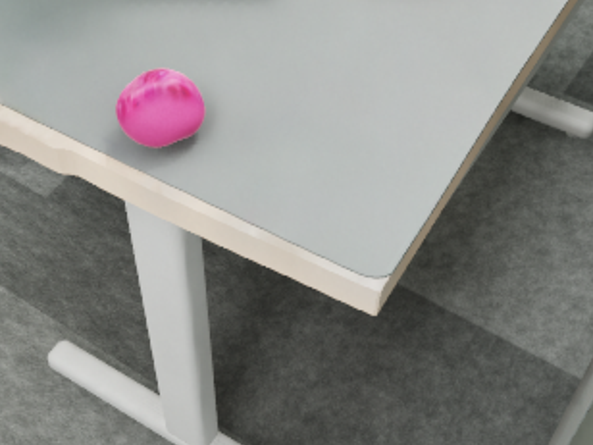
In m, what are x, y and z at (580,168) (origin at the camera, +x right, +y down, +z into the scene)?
(0.564, -0.107, 1.973)

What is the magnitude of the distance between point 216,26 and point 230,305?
800 mm

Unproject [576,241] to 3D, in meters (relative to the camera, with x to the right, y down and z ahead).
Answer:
(0.525, 0.037, 1.856)

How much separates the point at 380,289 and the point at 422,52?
0.992 feet

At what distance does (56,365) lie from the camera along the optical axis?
160.6 centimetres

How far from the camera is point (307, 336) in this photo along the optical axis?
170.7cm

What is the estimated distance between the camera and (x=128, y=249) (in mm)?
1816

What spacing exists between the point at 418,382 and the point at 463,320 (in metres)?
0.15

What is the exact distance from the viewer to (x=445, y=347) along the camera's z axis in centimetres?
170.1

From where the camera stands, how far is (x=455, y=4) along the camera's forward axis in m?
1.06

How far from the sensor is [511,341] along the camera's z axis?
67.43 inches

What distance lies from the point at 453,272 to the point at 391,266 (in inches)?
38.99

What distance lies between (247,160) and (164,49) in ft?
0.60

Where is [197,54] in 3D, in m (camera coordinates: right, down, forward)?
(-0.104, -0.175, 1.001)

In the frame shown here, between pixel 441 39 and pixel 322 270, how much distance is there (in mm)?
322

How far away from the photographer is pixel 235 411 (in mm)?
1609

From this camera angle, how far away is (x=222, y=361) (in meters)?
1.67

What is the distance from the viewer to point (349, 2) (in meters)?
1.06
